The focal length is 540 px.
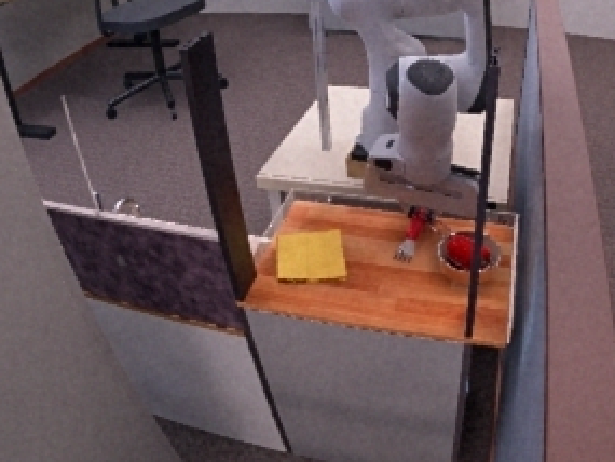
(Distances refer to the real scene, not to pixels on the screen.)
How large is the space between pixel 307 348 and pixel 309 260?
14.2 cm

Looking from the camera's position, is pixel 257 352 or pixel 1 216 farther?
pixel 257 352

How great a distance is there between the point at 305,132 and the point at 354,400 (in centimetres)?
67.6

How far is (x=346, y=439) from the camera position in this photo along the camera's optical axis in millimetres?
1020

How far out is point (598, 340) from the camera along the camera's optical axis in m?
0.436

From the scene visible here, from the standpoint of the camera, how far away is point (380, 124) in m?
1.038

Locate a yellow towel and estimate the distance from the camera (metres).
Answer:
(316, 255), 0.889 metres

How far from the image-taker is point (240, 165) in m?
2.103

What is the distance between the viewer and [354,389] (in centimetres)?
89.4

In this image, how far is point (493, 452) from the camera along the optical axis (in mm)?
1015

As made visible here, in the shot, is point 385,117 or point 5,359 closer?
point 5,359

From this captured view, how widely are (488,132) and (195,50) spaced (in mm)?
349

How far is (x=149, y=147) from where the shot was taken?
90.34 inches

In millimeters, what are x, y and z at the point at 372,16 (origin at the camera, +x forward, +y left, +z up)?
(891, -102, 372)

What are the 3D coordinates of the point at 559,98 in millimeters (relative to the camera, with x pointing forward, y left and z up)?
(823, -419, 223)

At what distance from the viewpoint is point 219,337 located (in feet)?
3.041

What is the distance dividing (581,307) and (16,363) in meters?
0.583

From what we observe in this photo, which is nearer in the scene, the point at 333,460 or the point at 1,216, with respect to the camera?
the point at 1,216
